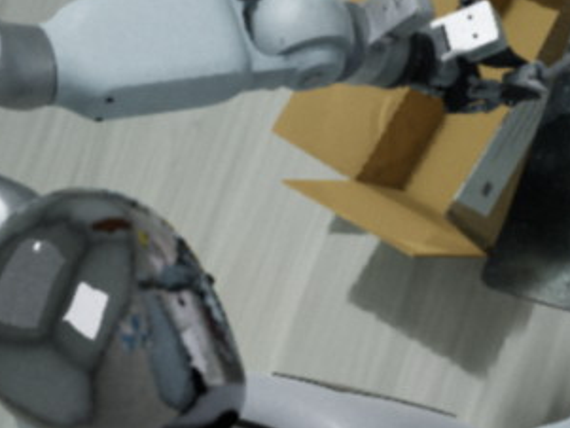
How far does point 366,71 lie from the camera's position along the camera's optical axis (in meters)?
2.607

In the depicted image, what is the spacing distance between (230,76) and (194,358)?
22.10 inches

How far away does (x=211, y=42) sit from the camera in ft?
8.232

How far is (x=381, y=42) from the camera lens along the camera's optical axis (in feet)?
8.520

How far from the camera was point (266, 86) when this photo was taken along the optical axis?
2.563 m

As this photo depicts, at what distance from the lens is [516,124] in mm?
2998

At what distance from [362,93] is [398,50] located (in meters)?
0.580

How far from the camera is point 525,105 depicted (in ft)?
9.834

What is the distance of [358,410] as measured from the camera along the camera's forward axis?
2.113m

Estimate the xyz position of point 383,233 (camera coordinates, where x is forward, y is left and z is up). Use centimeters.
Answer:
(302.8, -10.3, -2.1)

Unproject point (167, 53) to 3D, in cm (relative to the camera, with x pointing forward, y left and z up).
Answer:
(248.9, 10.1, 13.7)

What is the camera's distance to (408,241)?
3024 mm

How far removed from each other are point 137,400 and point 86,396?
4.0 cm

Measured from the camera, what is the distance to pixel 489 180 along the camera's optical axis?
300.2 centimetres

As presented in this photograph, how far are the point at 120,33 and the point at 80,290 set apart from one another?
23.37 inches

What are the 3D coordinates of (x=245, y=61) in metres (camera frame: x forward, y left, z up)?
(2.522, 0.035, 0.133)
